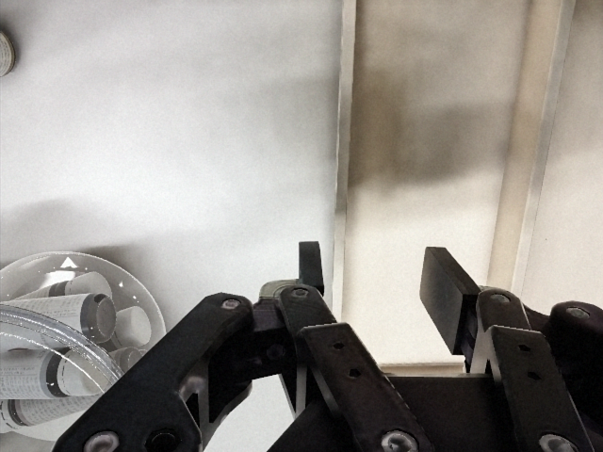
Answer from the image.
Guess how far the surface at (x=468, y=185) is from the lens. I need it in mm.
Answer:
238mm
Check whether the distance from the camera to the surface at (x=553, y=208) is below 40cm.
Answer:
yes
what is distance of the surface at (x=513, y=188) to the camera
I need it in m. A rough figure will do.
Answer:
0.23m
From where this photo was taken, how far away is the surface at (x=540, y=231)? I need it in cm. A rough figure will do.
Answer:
25cm
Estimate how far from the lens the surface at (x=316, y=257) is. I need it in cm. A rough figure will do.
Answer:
15cm
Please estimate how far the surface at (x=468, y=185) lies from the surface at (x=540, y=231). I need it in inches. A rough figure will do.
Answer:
2in
